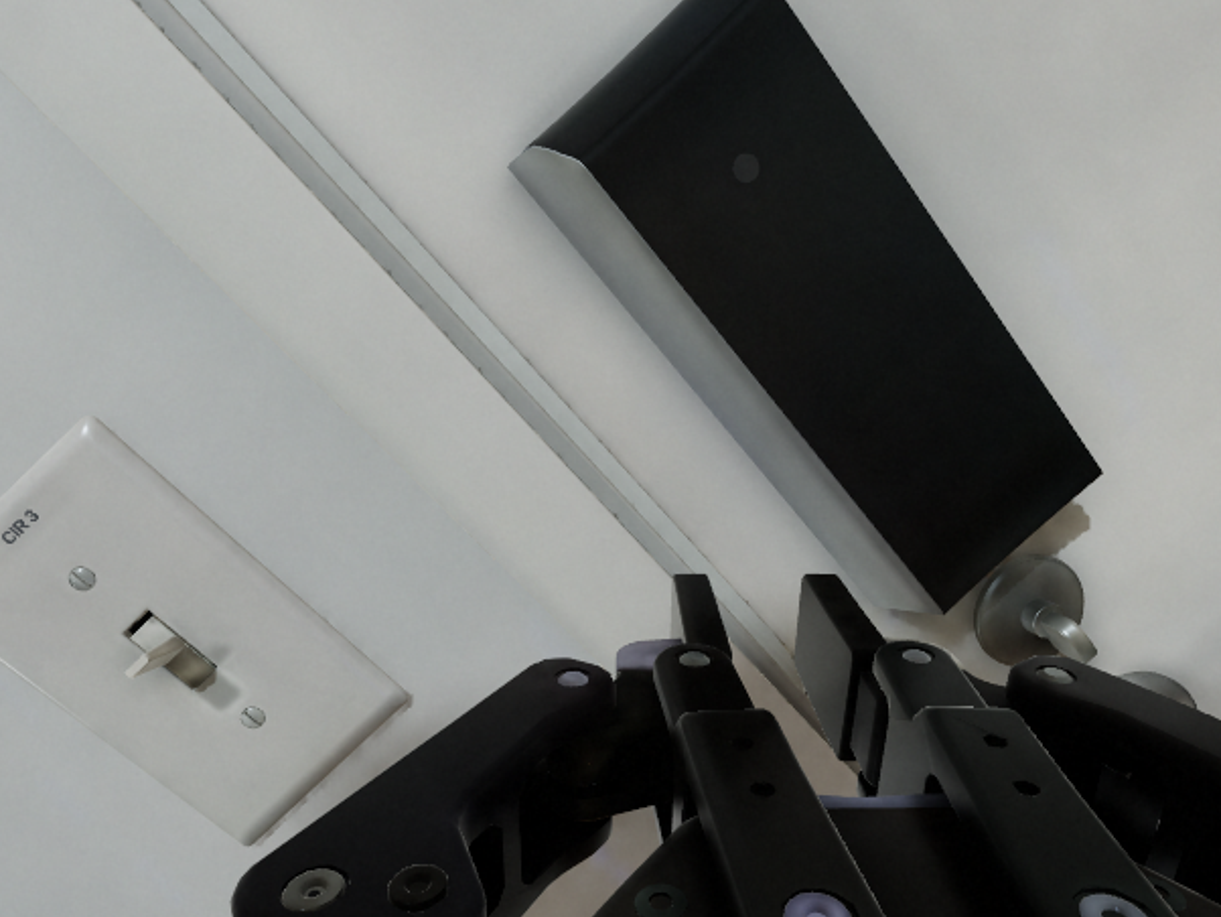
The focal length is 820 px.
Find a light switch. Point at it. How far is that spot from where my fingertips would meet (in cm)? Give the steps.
Where the fingertips would meet: at (749, 616), depth ≈ 17.0 cm
Light switch: at (94, 556), depth ≈ 22.2 cm
Ahead = object depth − fingertip depth = 22.2 − 17.0 = 5.2 cm
Right of the fingertips ≈ -17.0 cm
Down from the fingertips ≈ -1.3 cm
Total distance = √(ahead² + right² + down²) = √(5.2² + (-17.0)² + (-1.3)²) = 17.8 cm
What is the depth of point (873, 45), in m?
0.23
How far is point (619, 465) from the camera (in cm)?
24.8
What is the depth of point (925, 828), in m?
0.09
